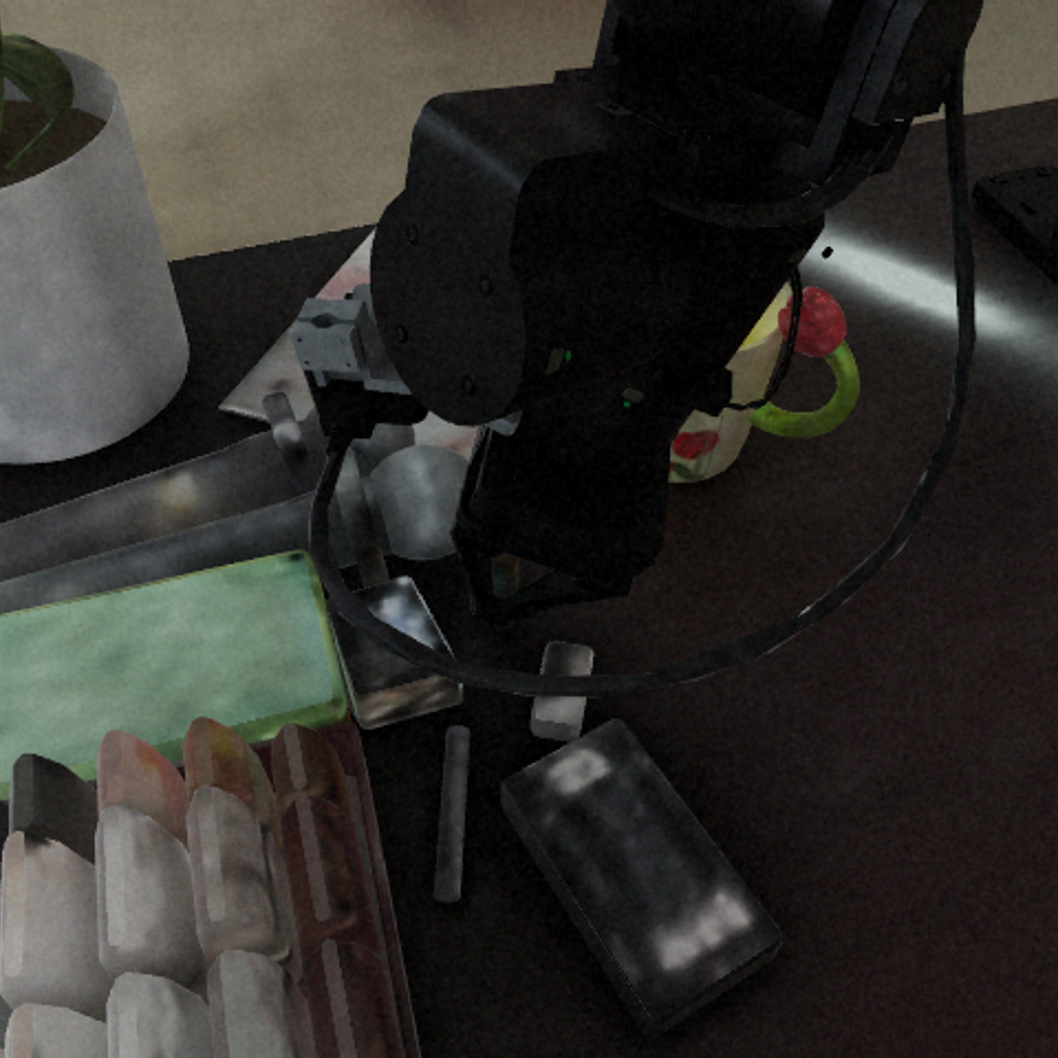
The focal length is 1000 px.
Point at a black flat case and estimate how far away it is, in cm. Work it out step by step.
Position in the image: (627, 911)
Edge pixels: (557, 749), (720, 994)
Size in pixels = sqrt((720 - 557)^2 + (994 - 749)^2) = 294 px
Real size: about 10.5 cm
Distance from the camera = focal length * real size / size in pixels = 1000 * 10.5 / 294 = 35.7 cm
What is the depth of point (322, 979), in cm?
31.0
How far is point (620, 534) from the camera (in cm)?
32.8
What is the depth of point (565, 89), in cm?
24.0
